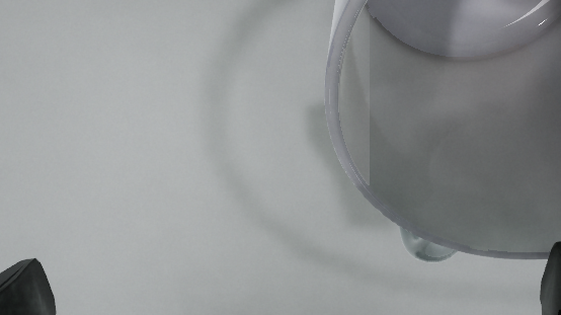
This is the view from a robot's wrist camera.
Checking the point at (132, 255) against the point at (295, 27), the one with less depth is the point at (295, 27).
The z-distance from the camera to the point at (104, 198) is twenty-six centimetres.
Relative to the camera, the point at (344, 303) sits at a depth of twenty-eight centimetres.
